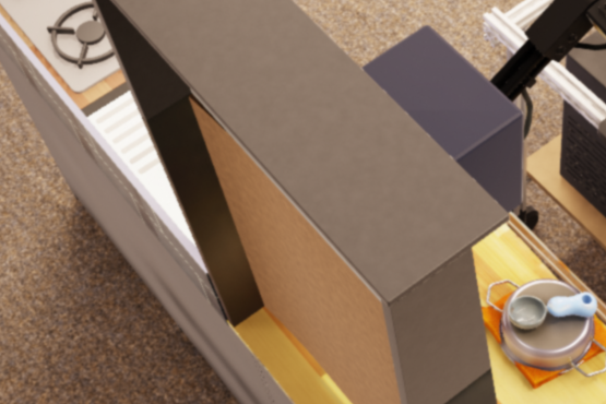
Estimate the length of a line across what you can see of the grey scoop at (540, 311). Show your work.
True span ≈ 8.5 cm
Endpoints: (507, 313), (597, 308)
Apparent span = √((597 − 507)² + (313 − 308)²) = 90 px
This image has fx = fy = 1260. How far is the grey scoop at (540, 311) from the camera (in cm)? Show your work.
Depth = focal length × true span / apparent span = 1260 × 8.5 / 90 = 119.0 cm
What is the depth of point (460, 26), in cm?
214.4
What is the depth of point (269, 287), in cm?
121.7
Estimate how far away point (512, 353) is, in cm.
123.2
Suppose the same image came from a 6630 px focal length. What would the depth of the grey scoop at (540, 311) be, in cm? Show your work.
Depth = focal length × true span / apparent span = 6630 × 8.5 / 90 = 626.2 cm
